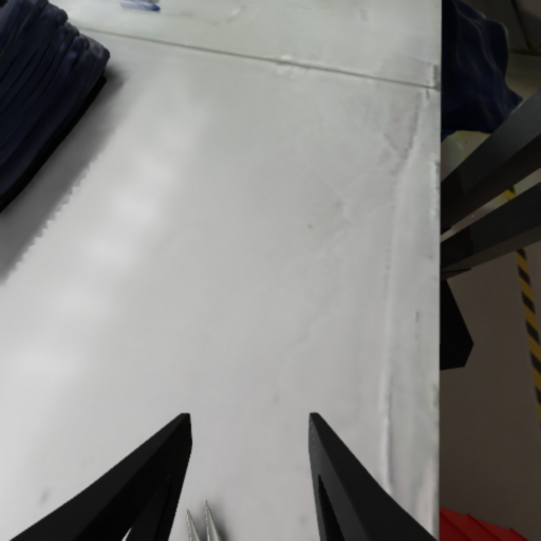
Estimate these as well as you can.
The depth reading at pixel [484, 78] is 0.61 m.
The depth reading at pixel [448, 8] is 0.56 m.
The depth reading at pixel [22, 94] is 0.25 m.
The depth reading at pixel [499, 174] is 0.31 m.
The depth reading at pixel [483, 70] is 0.61 m.
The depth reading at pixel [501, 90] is 0.64 m.
